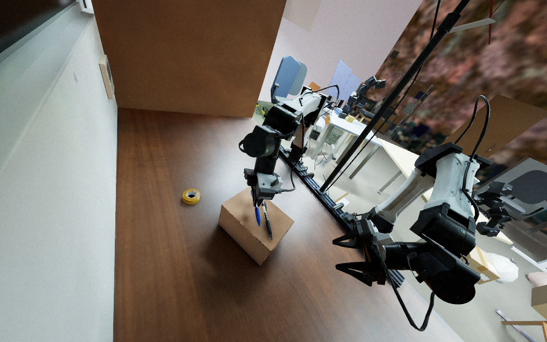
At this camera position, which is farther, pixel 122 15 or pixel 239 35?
pixel 239 35

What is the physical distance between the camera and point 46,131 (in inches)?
7.81

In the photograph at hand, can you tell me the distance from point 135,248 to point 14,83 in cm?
37.8

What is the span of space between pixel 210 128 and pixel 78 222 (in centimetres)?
80.6

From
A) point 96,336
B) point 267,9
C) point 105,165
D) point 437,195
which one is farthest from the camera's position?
point 267,9

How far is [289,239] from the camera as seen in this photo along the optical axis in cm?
59.1

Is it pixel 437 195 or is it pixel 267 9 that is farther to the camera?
pixel 267 9

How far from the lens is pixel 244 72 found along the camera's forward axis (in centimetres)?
102.0

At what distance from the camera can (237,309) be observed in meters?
0.40

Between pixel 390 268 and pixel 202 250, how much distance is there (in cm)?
47.1

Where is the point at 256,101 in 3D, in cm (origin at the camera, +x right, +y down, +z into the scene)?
(-12.8, -51.2, 120.9)

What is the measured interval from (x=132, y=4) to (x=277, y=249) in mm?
1067

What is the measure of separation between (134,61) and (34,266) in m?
0.93

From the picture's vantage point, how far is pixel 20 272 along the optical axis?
133 millimetres

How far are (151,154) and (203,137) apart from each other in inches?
10.61

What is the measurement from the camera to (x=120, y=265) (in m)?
0.39

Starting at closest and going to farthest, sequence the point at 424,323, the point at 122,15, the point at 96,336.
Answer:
1. the point at 96,336
2. the point at 424,323
3. the point at 122,15

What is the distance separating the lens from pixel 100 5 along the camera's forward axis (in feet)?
1.96

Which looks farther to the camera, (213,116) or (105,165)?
(213,116)

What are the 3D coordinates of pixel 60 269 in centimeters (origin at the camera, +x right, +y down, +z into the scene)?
(-24.1, 11.1, 18.4)

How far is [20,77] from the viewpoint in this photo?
0.22 metres

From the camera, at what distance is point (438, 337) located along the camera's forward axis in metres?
0.51

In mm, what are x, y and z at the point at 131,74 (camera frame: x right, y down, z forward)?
(-665, -455, 766)
